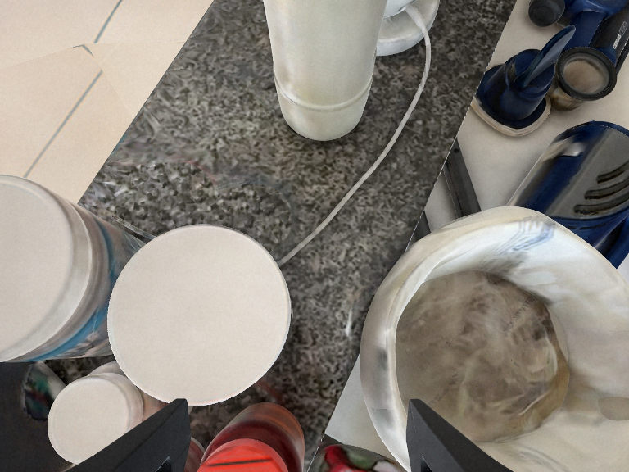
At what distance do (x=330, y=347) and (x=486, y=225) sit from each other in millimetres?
142

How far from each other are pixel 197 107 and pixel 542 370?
36.3 cm

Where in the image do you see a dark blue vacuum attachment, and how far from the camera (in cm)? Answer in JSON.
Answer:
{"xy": [499, 97], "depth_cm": 48.1}

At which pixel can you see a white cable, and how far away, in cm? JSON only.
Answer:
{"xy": [420, 22], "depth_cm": 32.6}

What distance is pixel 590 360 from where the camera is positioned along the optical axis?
1.004 feet

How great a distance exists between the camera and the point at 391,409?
247mm

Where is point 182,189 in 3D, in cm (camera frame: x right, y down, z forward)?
(-11.0, -3.8, 33.4)

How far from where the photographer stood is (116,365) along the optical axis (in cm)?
22.6

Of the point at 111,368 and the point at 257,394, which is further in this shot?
the point at 257,394

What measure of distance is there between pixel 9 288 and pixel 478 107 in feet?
1.668

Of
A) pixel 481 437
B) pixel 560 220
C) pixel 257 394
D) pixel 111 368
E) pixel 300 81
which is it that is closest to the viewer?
pixel 111 368

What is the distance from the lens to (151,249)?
0.693ft

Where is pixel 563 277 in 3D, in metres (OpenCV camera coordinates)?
(0.185, 0.031, 0.298)

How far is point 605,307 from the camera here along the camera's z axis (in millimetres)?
285

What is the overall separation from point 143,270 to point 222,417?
5.59 inches

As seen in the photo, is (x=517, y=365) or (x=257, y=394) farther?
(x=517, y=365)

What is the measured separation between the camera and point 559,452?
0.930ft

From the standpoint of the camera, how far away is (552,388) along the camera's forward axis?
327 mm

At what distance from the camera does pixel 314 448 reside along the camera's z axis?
28.7 centimetres
